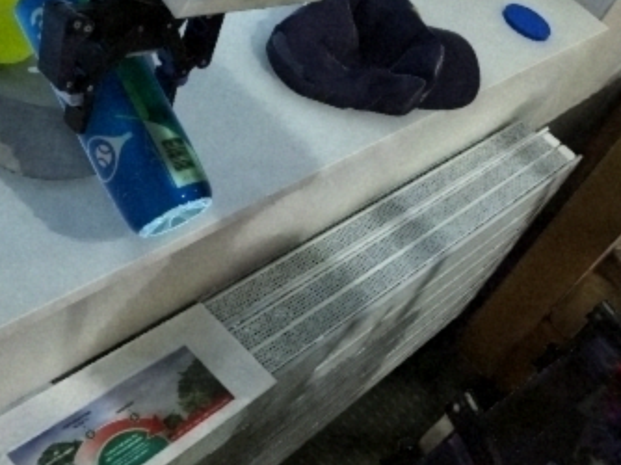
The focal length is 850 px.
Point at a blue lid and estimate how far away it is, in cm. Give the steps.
Position in the image: (514, 12)
Edges: (505, 8), (548, 37)
Size in pixels = sqrt((548 - 505)**2 + (37 - 8)**2) = 52 px
Actual size ~ 7.6 cm
Distance = focal length * actual size / size in pixels = 850 * 7.6 / 52 = 124.2 cm
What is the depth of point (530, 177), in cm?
132.5
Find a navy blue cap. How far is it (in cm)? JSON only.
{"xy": [402, 73], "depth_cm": 97.5}
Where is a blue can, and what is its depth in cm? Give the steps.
Position in the image: (129, 168)
Edges: (96, 171), (182, 126)
Size in pixels = sqrt((182 - 96)**2 + (171 - 126)**2) = 97 px
Actual size ~ 7.2 cm
Distance = focal length * actual size / size in pixels = 850 * 7.2 / 97 = 63.1 cm
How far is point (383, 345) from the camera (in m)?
1.25
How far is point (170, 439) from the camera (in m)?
0.79
